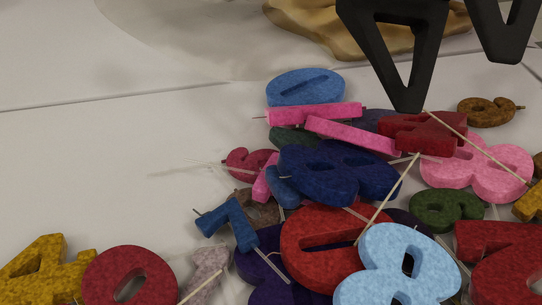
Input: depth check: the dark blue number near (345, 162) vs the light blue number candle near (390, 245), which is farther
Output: the dark blue number
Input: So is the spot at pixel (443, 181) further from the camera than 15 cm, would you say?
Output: yes
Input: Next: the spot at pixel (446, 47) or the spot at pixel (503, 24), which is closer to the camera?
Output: the spot at pixel (503, 24)
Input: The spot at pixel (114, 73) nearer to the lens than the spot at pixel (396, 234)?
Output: no
